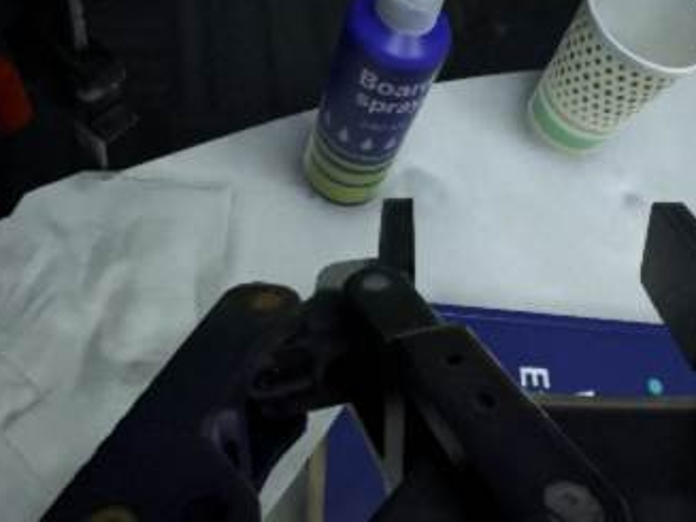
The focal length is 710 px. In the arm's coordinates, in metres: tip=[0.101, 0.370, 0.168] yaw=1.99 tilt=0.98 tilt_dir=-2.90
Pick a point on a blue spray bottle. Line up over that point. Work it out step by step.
Blue spray bottle: pixel (375, 60)
Spot straight below the gripper: (354, 414)
Error right in the picture ≈ -0.017 m (measured in the arm's xy plane; from this camera angle, the point appears right of the landing spot)
Error up in the picture ≈ 0.137 m
Picture right, in the arm's axes = (cos(yaw), sin(yaw)) = (cos(1.99), sin(1.99)) = (-0.407, 0.913)
Picture up, in the arm's axes = (-sin(yaw), cos(yaw)) = (-0.913, -0.407)
Move = error right × picture right + error up × picture up = -0.017 × (-0.407, 0.913) + 0.137 × (-0.913, -0.407) = (-0.118, -0.071) m
New position = tip + move = (0.101, 0.370) + (-0.118, -0.071) = (-0.017, 0.299) m
Length of the move = √((-0.118)² + (-0.071)²) = 0.138 m
Lined up before moving (within 0.02 m)? 0.138 ≥ 0.02, so no
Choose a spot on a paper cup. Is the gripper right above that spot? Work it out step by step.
Paper cup: pixel (645, 5)
Spot straight below the gripper: (354, 414)
Error right in the picture ≈ 0.172 m
Error up in the picture ≈ 0.270 m
Picture right, in the arm's axes = (cos(yaw), sin(yaw)) = (cos(1.99), sin(1.99)) = (-0.407, 0.913)
Picture up, in the arm's axes = (-sin(yaw), cos(yaw)) = (-0.913, -0.407)
Move = error right × picture right + error up × picture up = 0.172 × (-0.407, 0.913) + 0.270 × (-0.913, -0.407) = (-0.317, 0.047) m
New position = tip + move = (0.101, 0.370) + (-0.317, 0.047) = (-0.216, 0.417) m
Length of the move = √((-0.317)² + 0.047²) = 0.320 m
Lined up (within 0.02 m)? 0.320 ≥ 0.02, so no
